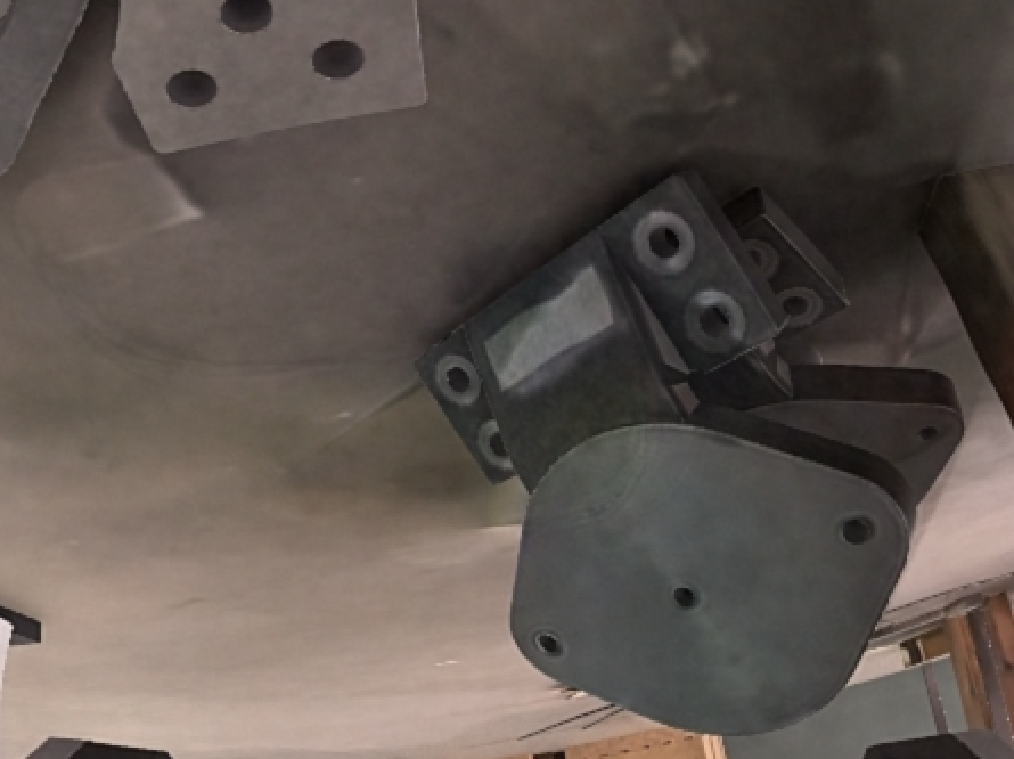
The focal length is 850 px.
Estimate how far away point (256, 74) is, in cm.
16.0
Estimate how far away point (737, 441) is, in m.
0.269
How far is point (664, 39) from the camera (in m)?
0.225
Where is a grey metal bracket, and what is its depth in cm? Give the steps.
Location: (732, 577)
Edge pixels: (521, 283), (813, 713)
Size in the image = √((813 − 521)² + (713 − 283)²) = 520 px
Real size ≈ 19.5 cm
Depth = focal length × real size / size in the image = 850 × 19.5 / 520 = 31.9 cm
